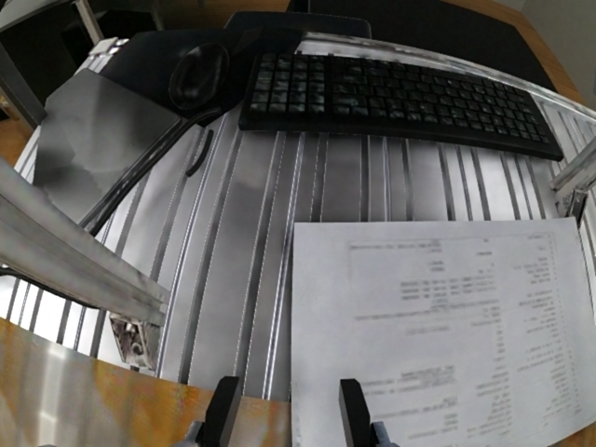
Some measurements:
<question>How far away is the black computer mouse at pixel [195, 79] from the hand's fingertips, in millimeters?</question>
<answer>The black computer mouse at pixel [195, 79] is located 283mm from the end effector's fingertips.</answer>
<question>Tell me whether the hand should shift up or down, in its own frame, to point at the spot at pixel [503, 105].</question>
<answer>To aim directly at the spot at pixel [503, 105], the end effector must shift, in its own frame, up.</answer>
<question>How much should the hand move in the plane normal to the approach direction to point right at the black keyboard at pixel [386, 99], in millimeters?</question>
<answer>The sideways and vertical offset from the gripper's axis to the black keyboard at pixel [386, 99] is 94mm to the right and 210mm up.</answer>
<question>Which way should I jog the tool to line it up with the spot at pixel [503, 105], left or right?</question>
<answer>To line up with the spot at pixel [503, 105], the gripper must shift right.</answer>
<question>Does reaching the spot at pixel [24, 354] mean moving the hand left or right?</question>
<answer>The spot at pixel [24, 354] is positioned to the gripper's left.</answer>
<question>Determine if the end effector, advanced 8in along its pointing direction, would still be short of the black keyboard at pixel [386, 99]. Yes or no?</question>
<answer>No</answer>
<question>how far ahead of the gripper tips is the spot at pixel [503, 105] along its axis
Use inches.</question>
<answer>The spot at pixel [503, 105] lies ahead of the gripper tips, along the gripper axis, by 5.9in.</answer>
